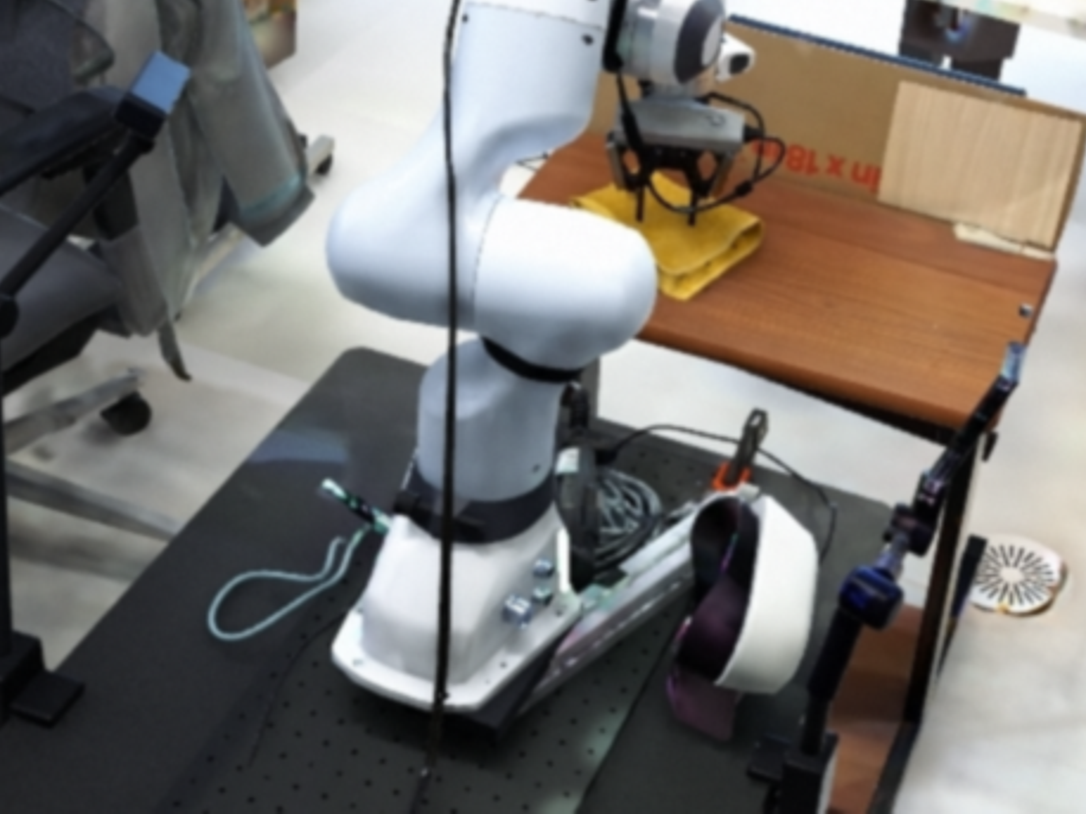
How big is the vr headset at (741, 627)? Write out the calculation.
Actual size ≈ 20.9 cm
Endpoints: (724, 739), (763, 496)
Apparent size = √((763 − 724)² + (739 − 496)²) = 246 px
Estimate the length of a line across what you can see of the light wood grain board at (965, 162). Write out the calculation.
Actual size ≈ 21.4 cm
Endpoints: (887, 144), (1066, 186)
Apparent size = √((1066 − 887)² + (186 − 144)²) = 184 px
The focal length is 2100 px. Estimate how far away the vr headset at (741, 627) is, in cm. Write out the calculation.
Depth = focal length × actual size ÷ apparent size = 2100 × 20.9 ÷ 246 = 178.4 cm
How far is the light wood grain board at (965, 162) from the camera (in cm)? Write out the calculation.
Depth = focal length × actual size ÷ apparent size = 2100 × 21.4 ÷ 184 = 244.2 cm
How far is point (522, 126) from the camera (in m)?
1.575
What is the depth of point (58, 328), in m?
2.403
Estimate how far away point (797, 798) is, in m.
1.746
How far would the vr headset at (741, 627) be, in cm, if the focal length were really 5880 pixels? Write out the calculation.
Depth = focal length × actual size ÷ apparent size = 5880 × 20.9 ÷ 246 = 499.6 cm
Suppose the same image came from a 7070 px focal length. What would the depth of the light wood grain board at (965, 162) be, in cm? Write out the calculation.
Depth = focal length × actual size ÷ apparent size = 7070 × 21.4 ÷ 184 = 822.3 cm
